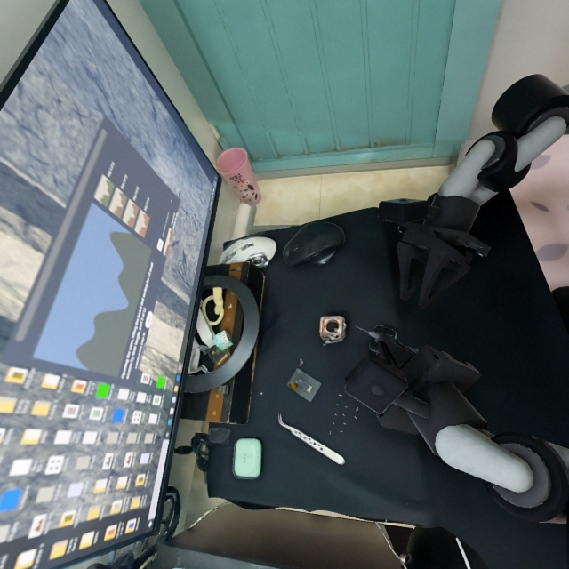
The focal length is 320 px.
In this image, the depth of the black cable at pixel (147, 555) is roughly 0.425 m.
Measured from the camera, the pink tall cup at pixel (246, 183) is 0.988 m away.
Pixel (457, 420) sits 0.291 m from the camera.
The distance from the camera to pixel (470, 249) is 0.420 m.
The z-distance from the camera to the black computer mouse at pixel (309, 244) is 0.617 m.
